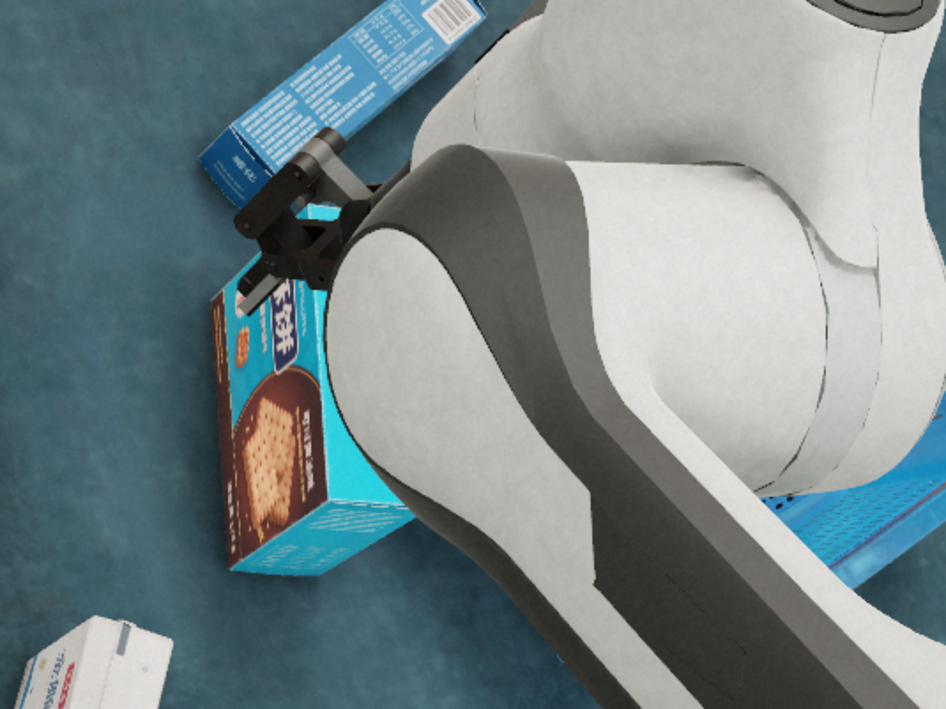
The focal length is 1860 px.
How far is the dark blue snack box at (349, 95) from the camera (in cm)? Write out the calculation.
Actual size ≈ 4.9 cm
Endpoints: (318, 55), (369, 120)
Size in the image = √((369 − 318)² + (120 − 55)²) = 83 px
Distance = focal length × actual size ÷ size in the image = 1860 × 4.9 ÷ 83 = 109.8 cm
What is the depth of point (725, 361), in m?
0.474
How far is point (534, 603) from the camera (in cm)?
44.7
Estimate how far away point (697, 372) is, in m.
0.470
